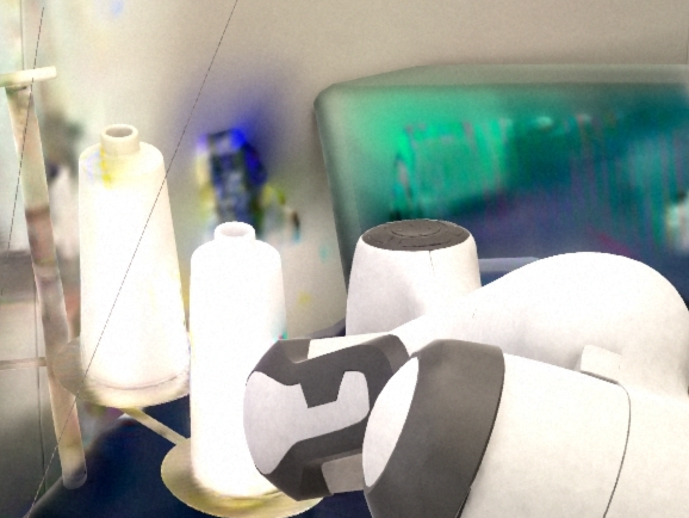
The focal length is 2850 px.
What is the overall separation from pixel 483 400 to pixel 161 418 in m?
1.09

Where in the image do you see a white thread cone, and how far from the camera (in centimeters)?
(150, 309), 219.0 centimeters

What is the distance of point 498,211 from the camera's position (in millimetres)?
2641

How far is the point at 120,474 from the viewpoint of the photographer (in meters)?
2.37

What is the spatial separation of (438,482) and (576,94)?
1.42m

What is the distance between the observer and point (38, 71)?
2.16m

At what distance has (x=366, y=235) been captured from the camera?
1827 millimetres

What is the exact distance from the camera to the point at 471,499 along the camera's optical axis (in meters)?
1.34

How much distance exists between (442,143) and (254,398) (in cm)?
94.3

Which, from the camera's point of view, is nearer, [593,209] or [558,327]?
[558,327]

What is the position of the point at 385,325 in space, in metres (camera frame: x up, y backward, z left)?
(-0.042, -1.815, -0.026)

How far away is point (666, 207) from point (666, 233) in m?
0.03

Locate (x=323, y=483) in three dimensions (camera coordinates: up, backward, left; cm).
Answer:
(-13.7, -173.7, 1.3)

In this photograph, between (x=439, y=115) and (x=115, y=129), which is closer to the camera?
(x=115, y=129)

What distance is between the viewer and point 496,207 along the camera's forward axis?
104.03 inches

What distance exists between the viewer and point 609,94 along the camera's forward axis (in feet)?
8.97

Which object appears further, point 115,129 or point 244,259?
point 115,129

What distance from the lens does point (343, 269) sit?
2591mm
